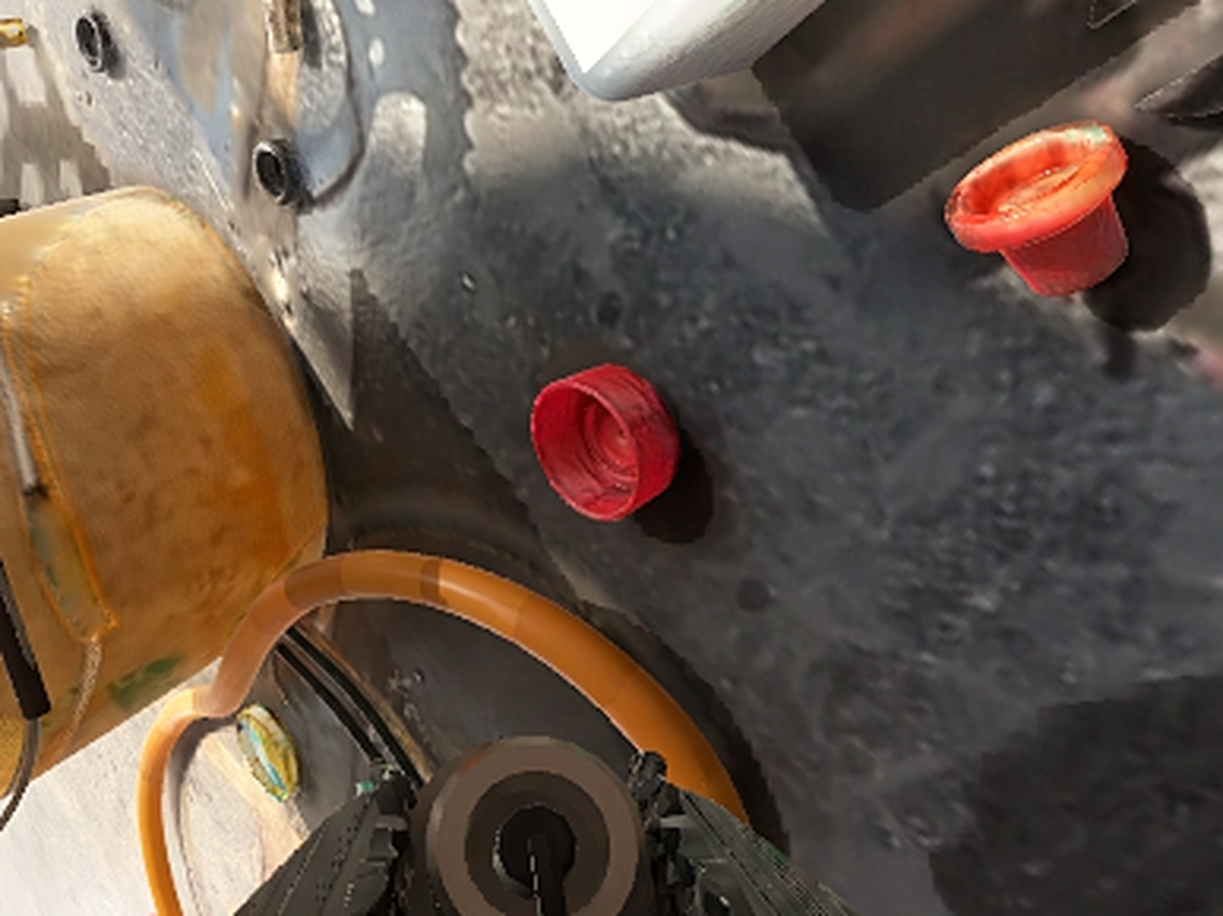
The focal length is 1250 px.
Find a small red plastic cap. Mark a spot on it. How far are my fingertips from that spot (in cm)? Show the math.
Where the fingertips would meet: at (522, 846), depth ≈ 10.0 cm
Small red plastic cap: at (1060, 222), depth ≈ 22.1 cm
Forward = object depth − fingertip depth = 22.1 − 10.0 = 12.1 cm
Right of the fingertips ≈ 10.0 cm
Down from the fingertips ≈ -6.9 cm
Distance = √(forward² + right² + down²) = √(12.1² + 10.0² + (-6.9)²) = 17.1 cm
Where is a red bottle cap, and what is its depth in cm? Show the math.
Position in the image: (576, 434)
Opposite edges: (573, 376), (638, 505)
Size in the image = √((638 − 573)² + (505 − 376)²) = 144 px
Real size ≈ 4.0 cm
Distance = focal length × real size ÷ size in the image = 1250 × 4.0 ÷ 144 = 34.7 cm
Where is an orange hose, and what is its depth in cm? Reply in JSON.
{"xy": [406, 570], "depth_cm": 39.8}
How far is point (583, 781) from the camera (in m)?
0.08
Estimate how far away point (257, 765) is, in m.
0.68
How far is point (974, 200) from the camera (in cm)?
24.3
